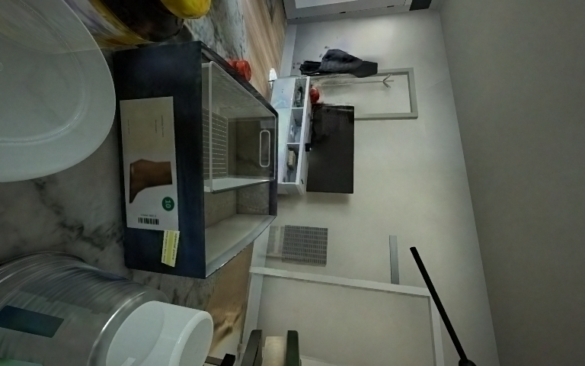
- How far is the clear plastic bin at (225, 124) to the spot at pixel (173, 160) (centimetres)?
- Approximately 27.5 centimetres.
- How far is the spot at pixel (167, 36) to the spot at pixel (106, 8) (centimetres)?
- Approximately 3.8 centimetres.
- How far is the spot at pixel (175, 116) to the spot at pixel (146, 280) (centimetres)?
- Approximately 24.0 centimetres.
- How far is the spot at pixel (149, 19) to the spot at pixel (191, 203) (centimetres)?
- Approximately 16.6 centimetres.
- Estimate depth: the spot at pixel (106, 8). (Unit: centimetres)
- Approximately 12.9 centimetres.
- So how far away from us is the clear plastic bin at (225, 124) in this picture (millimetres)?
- Approximately 483 millimetres.
